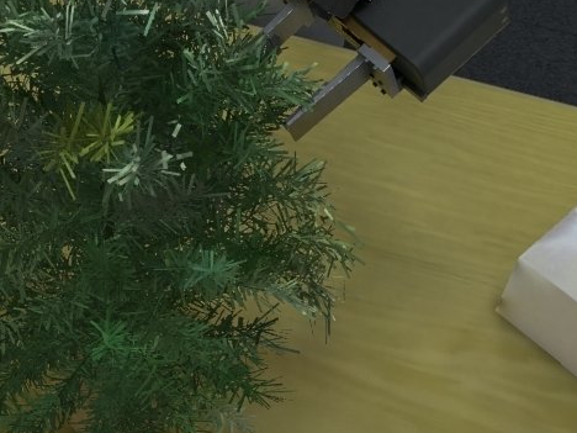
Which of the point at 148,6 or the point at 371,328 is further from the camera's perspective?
the point at 371,328

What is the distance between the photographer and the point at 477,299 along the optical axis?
1.034 m

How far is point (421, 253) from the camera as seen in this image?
105.8cm

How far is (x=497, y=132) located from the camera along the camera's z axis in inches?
45.59

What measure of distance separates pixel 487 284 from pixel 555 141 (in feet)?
0.611

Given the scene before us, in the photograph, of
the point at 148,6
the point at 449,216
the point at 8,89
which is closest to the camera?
the point at 148,6

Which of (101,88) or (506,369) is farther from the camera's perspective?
(506,369)

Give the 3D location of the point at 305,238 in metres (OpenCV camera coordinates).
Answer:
(0.010, 0.013, 0.756)

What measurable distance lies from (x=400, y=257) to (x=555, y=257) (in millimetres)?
137

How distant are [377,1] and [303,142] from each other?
0.332 meters

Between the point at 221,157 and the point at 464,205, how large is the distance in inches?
17.20

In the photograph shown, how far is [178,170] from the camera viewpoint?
718 millimetres

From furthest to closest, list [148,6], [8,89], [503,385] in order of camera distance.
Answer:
[503,385], [8,89], [148,6]

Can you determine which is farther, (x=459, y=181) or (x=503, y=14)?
(x=459, y=181)

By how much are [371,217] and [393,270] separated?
5.8cm

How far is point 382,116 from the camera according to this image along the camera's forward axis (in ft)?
3.794

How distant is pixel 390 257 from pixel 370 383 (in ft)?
0.413

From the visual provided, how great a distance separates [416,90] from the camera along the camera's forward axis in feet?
2.652

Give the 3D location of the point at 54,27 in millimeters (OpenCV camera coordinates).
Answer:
(-111, -90, 598)

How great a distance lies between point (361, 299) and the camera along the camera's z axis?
40.21 inches

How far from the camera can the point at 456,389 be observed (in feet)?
3.202

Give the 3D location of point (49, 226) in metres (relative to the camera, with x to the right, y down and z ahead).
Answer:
(-0.123, 0.005, 0.648)

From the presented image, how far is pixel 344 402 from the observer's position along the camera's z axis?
3.141 feet
